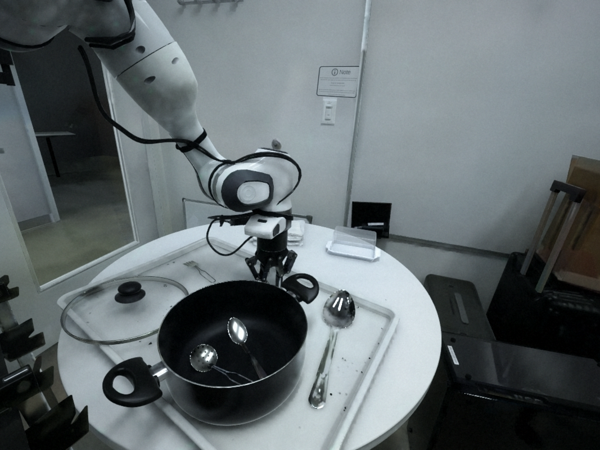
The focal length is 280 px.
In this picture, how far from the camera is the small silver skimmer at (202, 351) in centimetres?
50.9

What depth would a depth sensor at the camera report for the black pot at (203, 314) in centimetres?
55.7

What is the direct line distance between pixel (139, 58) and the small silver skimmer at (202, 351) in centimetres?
48.8

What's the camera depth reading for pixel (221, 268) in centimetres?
80.1

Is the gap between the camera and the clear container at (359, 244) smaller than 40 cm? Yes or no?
No

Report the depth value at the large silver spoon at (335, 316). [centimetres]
64.0

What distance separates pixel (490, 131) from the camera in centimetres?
124.3

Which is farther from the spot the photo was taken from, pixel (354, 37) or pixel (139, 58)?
pixel (354, 37)

